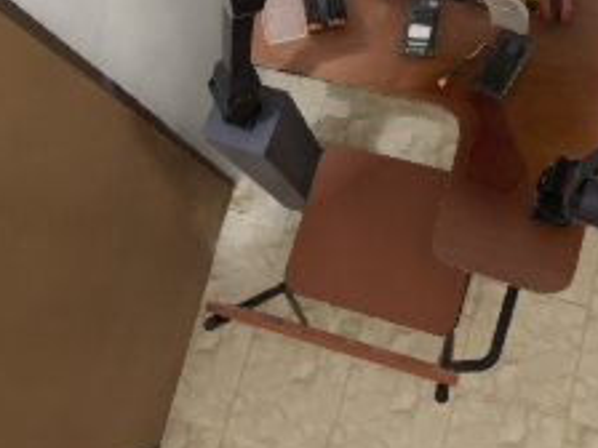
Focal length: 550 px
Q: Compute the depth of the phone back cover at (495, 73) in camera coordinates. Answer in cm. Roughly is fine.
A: 101cm
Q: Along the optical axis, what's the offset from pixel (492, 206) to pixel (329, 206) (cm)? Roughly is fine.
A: 34cm
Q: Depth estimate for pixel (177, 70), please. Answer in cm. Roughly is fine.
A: 133cm
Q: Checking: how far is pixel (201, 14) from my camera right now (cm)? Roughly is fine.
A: 137cm
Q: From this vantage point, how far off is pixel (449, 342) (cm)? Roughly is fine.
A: 110cm
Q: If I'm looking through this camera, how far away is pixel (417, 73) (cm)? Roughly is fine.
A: 104cm
